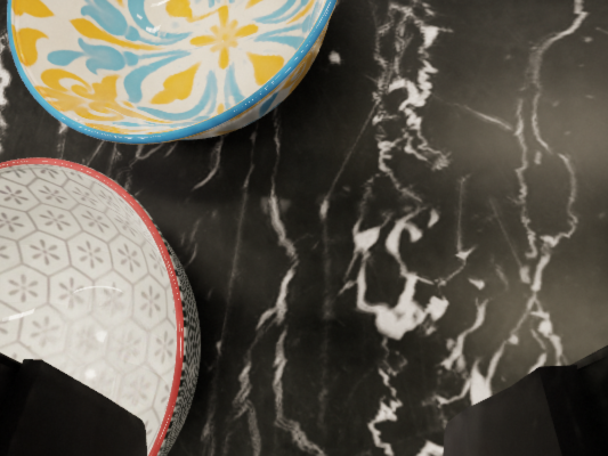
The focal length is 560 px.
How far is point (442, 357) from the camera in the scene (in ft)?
0.602

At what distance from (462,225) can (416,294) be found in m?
0.029

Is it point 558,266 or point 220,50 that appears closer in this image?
point 558,266

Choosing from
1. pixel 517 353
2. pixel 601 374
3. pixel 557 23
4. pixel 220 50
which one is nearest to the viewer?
pixel 601 374

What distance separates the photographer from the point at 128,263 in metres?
0.204

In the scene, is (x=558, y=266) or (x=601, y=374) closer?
(x=601, y=374)

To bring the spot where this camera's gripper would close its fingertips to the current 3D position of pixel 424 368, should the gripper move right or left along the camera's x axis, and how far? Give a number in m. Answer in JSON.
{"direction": "right", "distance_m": 0.039}

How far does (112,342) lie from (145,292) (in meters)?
0.022

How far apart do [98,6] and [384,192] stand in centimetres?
13.3

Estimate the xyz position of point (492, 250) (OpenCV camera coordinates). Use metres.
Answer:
(0.063, 0.007, 0.187)

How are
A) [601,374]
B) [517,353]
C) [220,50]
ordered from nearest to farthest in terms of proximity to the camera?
[601,374]
[517,353]
[220,50]

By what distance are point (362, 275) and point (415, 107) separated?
2.57 inches

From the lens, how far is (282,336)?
20.0cm

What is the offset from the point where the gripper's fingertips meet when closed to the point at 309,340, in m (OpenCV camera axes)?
(0.001, 0.012, 0.104)

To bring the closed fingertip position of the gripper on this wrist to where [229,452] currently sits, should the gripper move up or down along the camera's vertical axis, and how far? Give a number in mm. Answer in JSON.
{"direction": "down", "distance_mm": 50}

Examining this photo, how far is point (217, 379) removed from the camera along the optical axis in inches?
8.01

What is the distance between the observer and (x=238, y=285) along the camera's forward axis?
20.9 cm

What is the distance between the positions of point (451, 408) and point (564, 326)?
4.4cm

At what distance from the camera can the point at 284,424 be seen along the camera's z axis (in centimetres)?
19.3

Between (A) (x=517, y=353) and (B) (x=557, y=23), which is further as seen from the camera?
(B) (x=557, y=23)

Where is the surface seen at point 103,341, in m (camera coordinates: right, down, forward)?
(-0.073, 0.041, 0.206)

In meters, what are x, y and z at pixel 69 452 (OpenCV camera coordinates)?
(-0.028, 0.026, 0.067)

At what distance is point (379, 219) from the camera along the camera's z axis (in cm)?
20.0

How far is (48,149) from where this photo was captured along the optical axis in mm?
250

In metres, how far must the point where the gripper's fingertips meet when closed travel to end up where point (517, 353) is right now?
0.108

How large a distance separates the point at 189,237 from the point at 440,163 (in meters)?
0.099

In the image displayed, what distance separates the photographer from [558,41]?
19.7 centimetres
